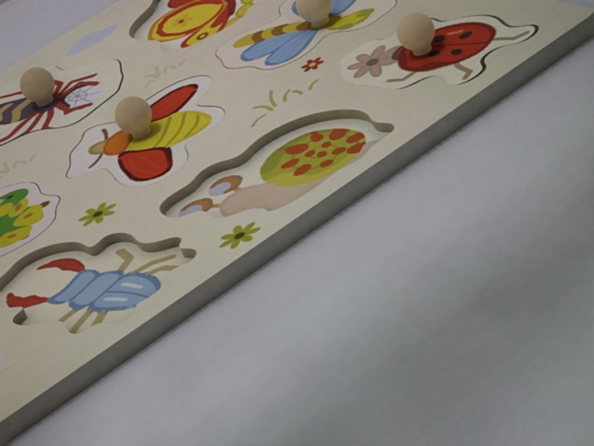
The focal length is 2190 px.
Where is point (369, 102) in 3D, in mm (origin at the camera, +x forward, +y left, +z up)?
(687, -23, 38)

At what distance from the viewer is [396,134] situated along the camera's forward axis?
0.66 metres

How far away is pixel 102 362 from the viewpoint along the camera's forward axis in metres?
0.61

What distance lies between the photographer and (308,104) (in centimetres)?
70.2

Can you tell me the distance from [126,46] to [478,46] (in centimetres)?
16.2

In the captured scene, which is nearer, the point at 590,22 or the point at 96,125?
the point at 590,22

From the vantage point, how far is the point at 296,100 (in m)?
0.71

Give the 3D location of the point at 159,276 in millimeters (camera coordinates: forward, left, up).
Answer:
(645, 40, -16)

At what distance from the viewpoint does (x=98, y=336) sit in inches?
24.37

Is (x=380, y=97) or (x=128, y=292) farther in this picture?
(x=380, y=97)

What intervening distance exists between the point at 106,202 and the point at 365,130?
3.38 inches

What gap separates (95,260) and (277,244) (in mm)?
65

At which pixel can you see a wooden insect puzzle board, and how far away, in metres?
(107, 262), 0.665 metres

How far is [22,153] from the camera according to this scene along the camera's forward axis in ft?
2.46

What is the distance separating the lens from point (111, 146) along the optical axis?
0.73 m

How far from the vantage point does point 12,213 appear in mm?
711

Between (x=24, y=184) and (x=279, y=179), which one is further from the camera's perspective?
(x=24, y=184)

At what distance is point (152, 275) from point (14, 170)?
11.2 centimetres
